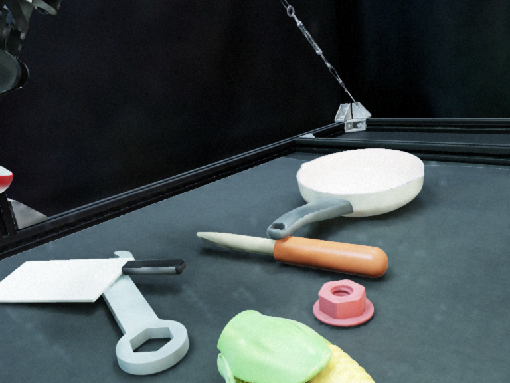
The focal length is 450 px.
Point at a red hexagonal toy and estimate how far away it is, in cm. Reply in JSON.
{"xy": [344, 298], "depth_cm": 24.8}
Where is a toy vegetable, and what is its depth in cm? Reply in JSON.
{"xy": [291, 349], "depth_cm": 16.3}
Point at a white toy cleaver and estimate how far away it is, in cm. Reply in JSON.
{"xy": [68, 284], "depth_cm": 31.9}
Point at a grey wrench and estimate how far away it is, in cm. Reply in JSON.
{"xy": [121, 305], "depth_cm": 28.2}
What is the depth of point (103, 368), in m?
0.237
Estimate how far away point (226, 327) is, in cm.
19.5
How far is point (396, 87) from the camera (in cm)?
76.8
